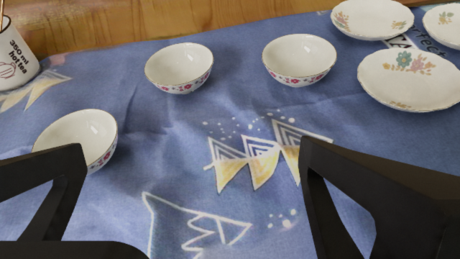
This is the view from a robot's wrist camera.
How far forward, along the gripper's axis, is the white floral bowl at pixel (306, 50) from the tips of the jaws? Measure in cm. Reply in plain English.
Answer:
30.5 centimeters more.
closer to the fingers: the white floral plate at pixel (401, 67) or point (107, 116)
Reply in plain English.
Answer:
Point (107, 116) is closer.
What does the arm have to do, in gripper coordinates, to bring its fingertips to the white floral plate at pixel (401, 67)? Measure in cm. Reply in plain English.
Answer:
Move the gripper 23.4 centimeters to the right, 4.5 centimeters down and 27.1 centimeters forward.
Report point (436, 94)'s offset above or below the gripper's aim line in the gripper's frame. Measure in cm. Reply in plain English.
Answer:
The gripper's vertical error to point (436, 94), expressed in its own frame, is 6.1 centimeters down.
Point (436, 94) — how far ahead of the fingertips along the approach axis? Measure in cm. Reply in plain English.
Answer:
I'd say 22.1 centimeters.
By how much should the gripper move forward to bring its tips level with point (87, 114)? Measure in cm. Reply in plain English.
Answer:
Something like 21.5 centimeters.
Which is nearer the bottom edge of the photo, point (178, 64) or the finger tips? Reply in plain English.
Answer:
The finger tips are nearer the bottom of the photo than point (178, 64).
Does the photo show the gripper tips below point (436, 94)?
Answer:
Yes.
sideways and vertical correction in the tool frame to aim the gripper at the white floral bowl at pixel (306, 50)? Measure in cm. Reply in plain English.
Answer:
The sideways and vertical offset from the gripper's axis to the white floral bowl at pixel (306, 50) is 11.9 centimeters to the right and 3.1 centimeters down.
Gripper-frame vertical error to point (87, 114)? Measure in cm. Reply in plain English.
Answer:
The up/down move of the end effector in its own frame that lines it up with point (87, 114) is 8.4 centimeters down.
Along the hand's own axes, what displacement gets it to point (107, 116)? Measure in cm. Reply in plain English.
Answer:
The fingertips will meet point (107, 116) after a gripper-frame move of 12.4 centimeters to the left, 8.2 centimeters down and 20.6 centimeters forward.
